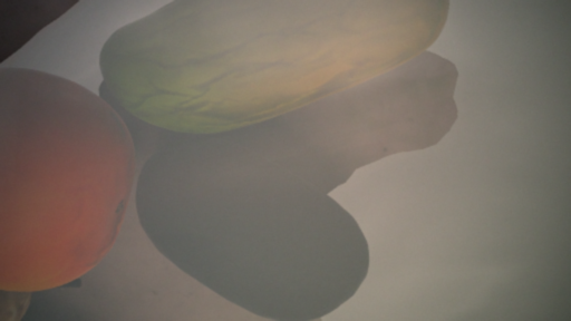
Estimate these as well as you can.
<question>Give me the direct distance from the spot at (6, 47) to the spot at (26, 27). (Unit: millimetres)</question>
<answer>12mm</answer>
<question>What is the true 3D distance from the spot at (0, 60) to the spot at (18, 33)? (Unit: millimetres)</question>
<answer>14mm</answer>
<question>Please give distance of the spot at (56, 1) from the spot at (12, 36). (Unit: millimetres)</question>
<answer>24mm</answer>
<question>How far is the spot at (26, 27) from where the picture was taken? (Unit: millimetres)</question>
<answer>233mm</answer>
